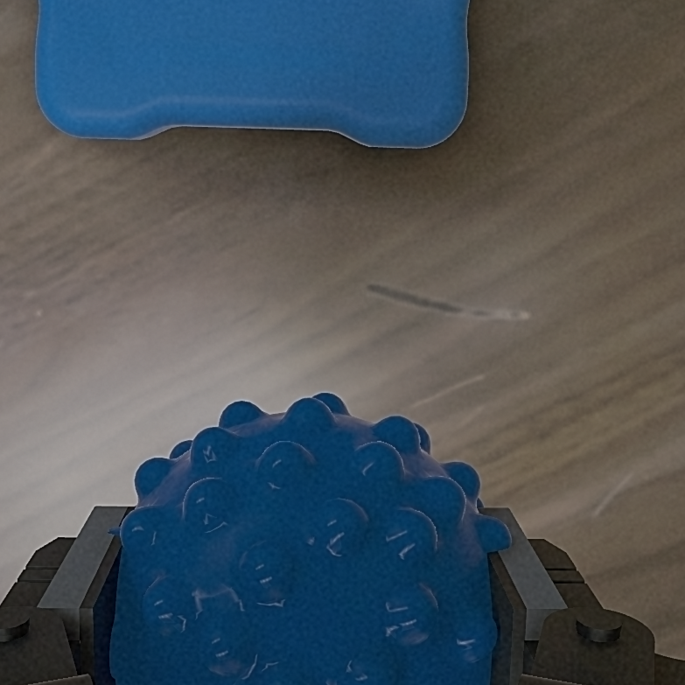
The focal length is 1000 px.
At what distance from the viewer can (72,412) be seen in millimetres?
234

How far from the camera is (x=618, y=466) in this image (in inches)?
9.44

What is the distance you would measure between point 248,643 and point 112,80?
0.402 ft

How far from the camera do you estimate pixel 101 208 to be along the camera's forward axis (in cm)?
22.5

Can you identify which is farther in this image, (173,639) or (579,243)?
(579,243)

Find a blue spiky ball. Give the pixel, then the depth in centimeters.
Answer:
(258, 588), 11.8 centimeters

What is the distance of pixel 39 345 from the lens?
0.231 metres

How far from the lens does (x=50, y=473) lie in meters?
0.237

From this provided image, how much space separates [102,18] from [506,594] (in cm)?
13.6

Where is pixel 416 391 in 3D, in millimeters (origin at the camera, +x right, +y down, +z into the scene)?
(17, 11, 235)

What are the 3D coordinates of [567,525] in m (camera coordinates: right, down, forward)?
(0.054, 0.044, 0.242)

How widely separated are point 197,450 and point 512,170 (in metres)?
0.121

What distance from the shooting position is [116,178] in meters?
0.224

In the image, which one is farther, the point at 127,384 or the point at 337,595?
the point at 127,384

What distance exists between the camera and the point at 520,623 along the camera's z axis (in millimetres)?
120

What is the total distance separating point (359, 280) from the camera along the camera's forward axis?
0.230 metres

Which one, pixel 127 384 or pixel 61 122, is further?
pixel 127 384
